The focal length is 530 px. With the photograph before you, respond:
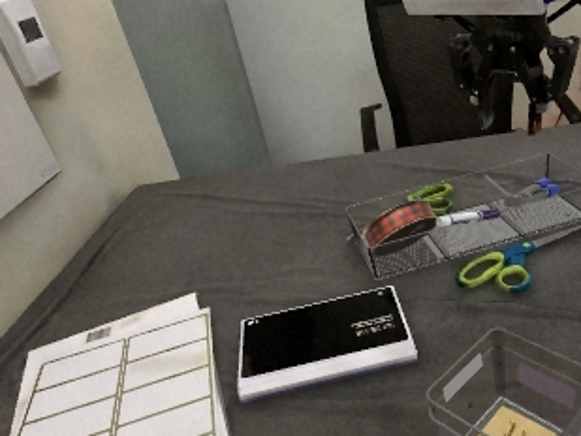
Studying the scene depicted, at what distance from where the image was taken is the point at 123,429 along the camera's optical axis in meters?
0.566

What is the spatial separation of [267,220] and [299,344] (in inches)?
13.92

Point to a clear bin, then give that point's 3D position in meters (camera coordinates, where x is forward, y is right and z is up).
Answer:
[519, 369], at (0.421, 0.197, -0.130)

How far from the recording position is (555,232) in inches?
26.99

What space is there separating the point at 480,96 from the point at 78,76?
2.524 feet

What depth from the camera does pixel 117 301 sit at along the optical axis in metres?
0.798

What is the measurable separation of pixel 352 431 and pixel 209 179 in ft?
2.419

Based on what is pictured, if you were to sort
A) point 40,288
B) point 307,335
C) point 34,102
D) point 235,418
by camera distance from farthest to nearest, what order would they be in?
point 34,102 > point 40,288 > point 307,335 > point 235,418

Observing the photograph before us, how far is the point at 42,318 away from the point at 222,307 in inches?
10.58

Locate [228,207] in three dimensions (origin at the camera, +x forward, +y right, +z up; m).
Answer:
(0.994, -0.107, 0.016)

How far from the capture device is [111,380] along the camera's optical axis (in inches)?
25.17

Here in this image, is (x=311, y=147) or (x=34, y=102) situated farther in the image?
(x=311, y=147)

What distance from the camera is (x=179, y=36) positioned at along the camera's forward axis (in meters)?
2.243

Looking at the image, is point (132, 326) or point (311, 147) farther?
point (311, 147)

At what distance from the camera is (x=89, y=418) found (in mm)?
594

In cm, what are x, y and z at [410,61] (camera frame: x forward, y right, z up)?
(161.2, 37.8, 48.0)

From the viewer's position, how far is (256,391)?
552mm

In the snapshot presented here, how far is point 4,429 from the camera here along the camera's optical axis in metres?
0.619
